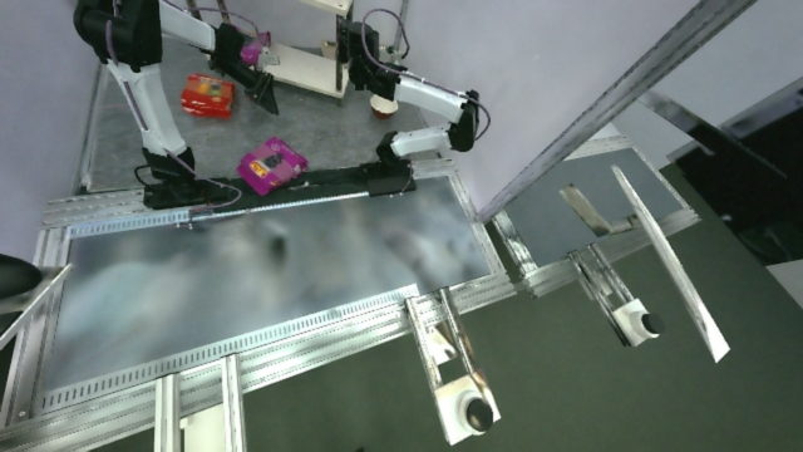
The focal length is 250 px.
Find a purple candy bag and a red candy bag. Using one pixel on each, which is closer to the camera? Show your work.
Purple candy bag: pixel (257, 171), depth ≈ 76.9 cm
Red candy bag: pixel (210, 93), depth ≈ 85.2 cm
Depths: 76.9 < 85.2
Answer: purple candy bag
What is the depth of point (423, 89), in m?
0.61
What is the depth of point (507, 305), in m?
1.68
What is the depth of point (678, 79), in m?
1.27
